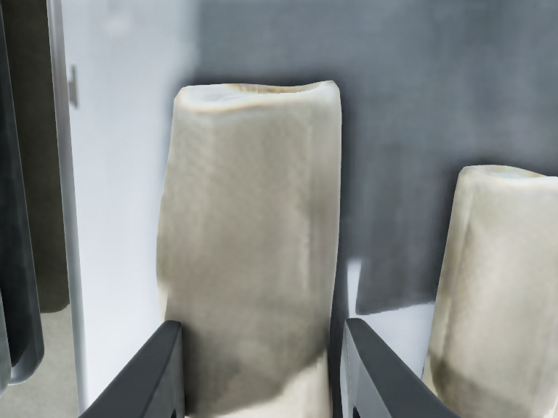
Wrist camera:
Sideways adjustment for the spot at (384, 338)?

Right: 2.3cm

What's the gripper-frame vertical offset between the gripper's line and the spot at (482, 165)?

Up: 2.6cm

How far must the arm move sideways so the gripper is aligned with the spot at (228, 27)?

Left: 0.5cm

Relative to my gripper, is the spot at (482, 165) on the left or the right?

Right

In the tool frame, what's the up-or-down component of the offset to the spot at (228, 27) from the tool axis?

Up: 4.9cm

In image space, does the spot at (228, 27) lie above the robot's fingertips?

Yes

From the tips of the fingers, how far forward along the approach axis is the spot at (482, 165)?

1.8cm

